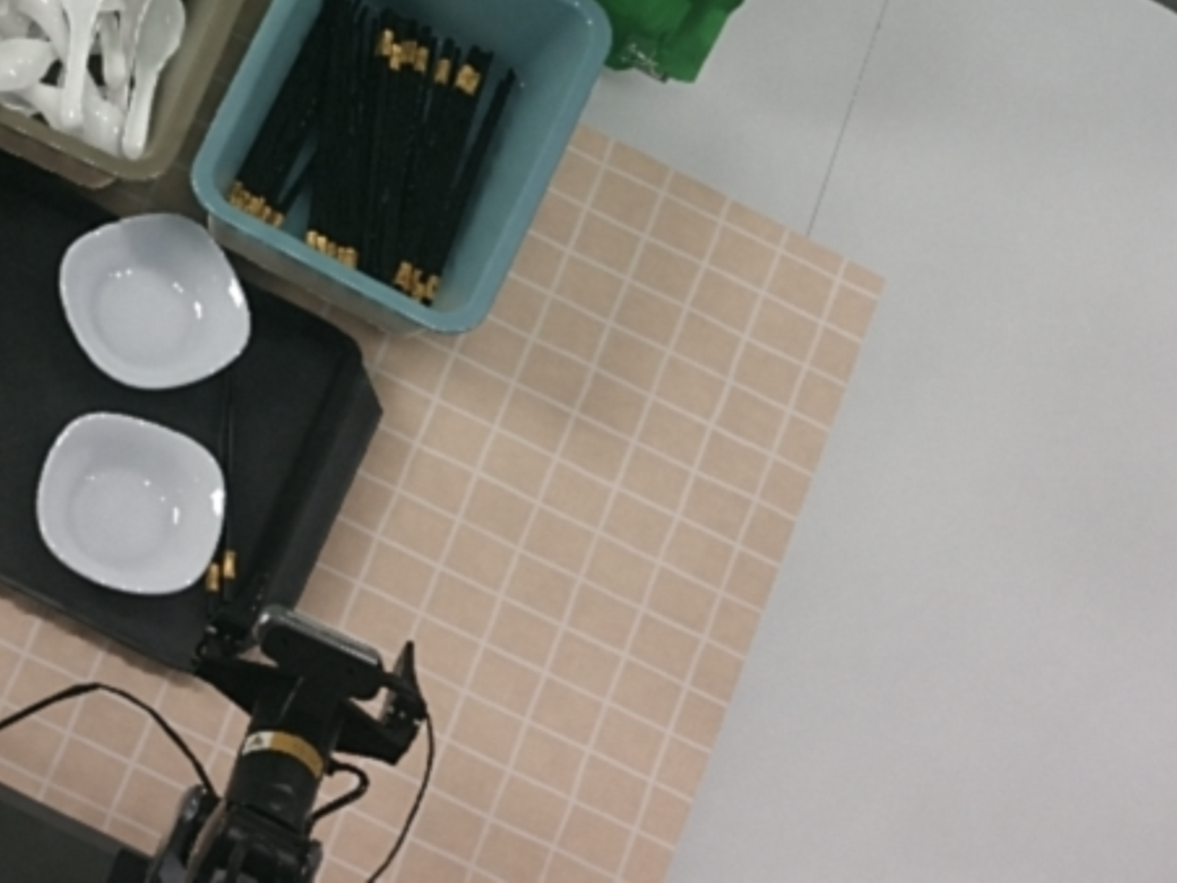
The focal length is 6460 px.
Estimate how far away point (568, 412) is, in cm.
450.8
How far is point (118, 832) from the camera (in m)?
4.259
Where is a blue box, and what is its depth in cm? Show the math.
Pixel: (542, 9)
Edges: (252, 42), (546, 189)
Apparent size = √((546 - 252)² + (189 - 42)²) = 329 px
Real size ≈ 22.7 cm
Depth = focal length × real size / apparent size = 6460 × 22.7 / 329 = 445.7 cm
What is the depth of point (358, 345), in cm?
445.4
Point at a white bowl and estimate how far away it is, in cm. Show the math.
Pixel: (196, 319)
Edges: (122, 221), (187, 385)
Apparent size = √((187 - 122)² + (385 - 221)²) = 176 px
Real size ≈ 12.6 cm
Depth = focal length × real size / apparent size = 6460 × 12.6 / 176 = 462.5 cm
